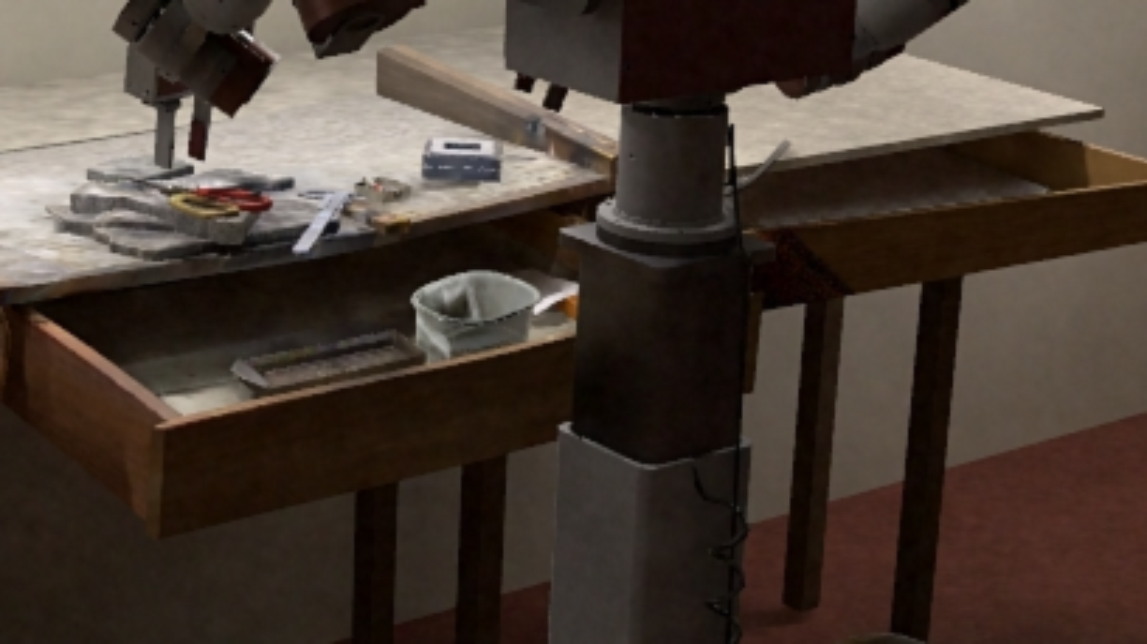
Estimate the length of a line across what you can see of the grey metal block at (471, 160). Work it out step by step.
Physical span ≈ 9.5 cm
Edge pixels: (422, 160), (502, 160)
Apparent span = 502 - 422 = 80 px
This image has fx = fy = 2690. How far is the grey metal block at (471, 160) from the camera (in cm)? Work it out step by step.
Distance = focal length * physical span / apparent span = 2690 * 9.5 / 80 = 319.4 cm
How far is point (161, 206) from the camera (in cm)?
292.7
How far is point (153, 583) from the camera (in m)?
3.96
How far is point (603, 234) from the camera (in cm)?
251.7
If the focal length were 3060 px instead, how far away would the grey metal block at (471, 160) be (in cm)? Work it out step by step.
Distance = focal length * physical span / apparent span = 3060 * 9.5 / 80 = 363.4 cm
